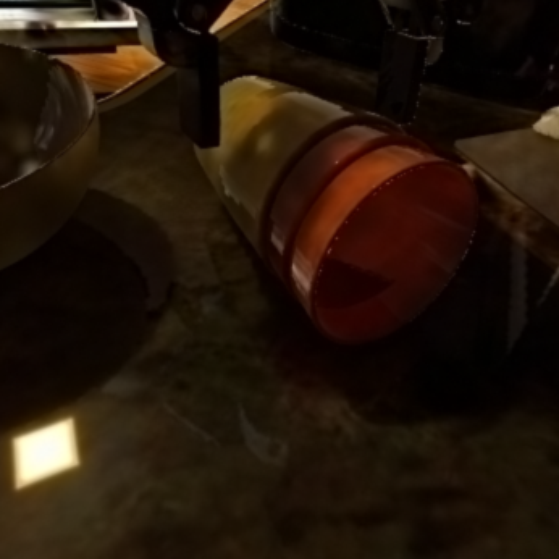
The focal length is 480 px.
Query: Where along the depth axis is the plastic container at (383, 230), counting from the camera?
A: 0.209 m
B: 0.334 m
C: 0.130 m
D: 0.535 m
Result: A
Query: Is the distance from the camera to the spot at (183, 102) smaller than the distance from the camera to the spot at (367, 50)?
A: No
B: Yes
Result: B
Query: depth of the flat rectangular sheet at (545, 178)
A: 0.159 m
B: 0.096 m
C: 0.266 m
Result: C
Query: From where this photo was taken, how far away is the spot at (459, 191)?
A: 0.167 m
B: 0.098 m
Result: A
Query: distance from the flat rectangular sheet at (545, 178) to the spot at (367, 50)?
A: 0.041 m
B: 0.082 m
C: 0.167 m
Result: C
